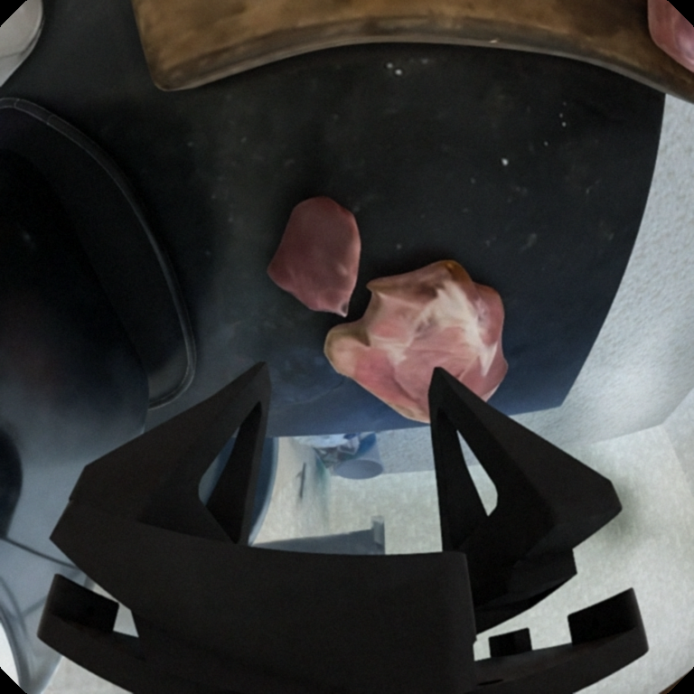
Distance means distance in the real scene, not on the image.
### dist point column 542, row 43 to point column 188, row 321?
Roughly 240 mm.

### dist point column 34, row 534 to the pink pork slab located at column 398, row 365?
Roughly 227 mm.

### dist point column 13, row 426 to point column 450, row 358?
Roughly 229 mm.

